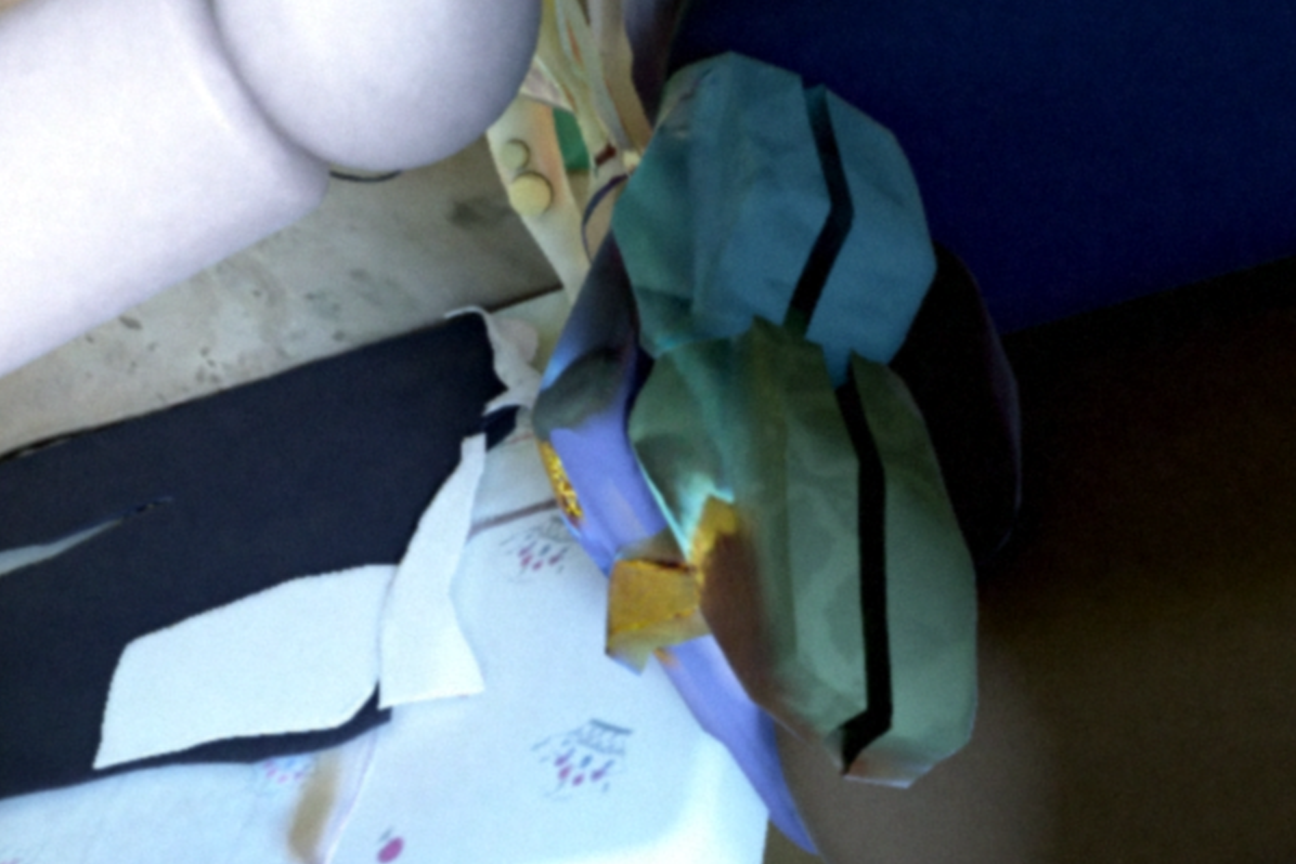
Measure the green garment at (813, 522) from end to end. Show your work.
Real size: about 18.4 cm
Edge pixels: (736, 334), (919, 776)
Size in pixels = sqrt((919 - 736)^2 + (776 - 334)^2) = 478 px
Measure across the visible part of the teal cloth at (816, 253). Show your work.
Real size: about 13.5 cm
Edge pixels: (630, 176), (923, 298)
Size in pixels = sqrt((923 - 630)^2 + (298 - 176)^2) = 317 px
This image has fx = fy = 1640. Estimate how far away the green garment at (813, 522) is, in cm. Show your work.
Depth = focal length * real size / size in pixels = 1640 * 18.4 / 478 = 63.1 cm
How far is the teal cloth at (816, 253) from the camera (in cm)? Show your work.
Depth = focal length * real size / size in pixels = 1640 * 13.5 / 317 = 69.8 cm
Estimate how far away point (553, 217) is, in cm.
95.5
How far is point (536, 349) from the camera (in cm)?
112.6
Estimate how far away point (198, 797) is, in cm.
96.0
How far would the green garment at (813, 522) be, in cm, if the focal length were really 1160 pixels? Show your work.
Depth = focal length * real size / size in pixels = 1160 * 18.4 / 478 = 44.7 cm
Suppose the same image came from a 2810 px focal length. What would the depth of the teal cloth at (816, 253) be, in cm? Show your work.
Depth = focal length * real size / size in pixels = 2810 * 13.5 / 317 = 119.7 cm
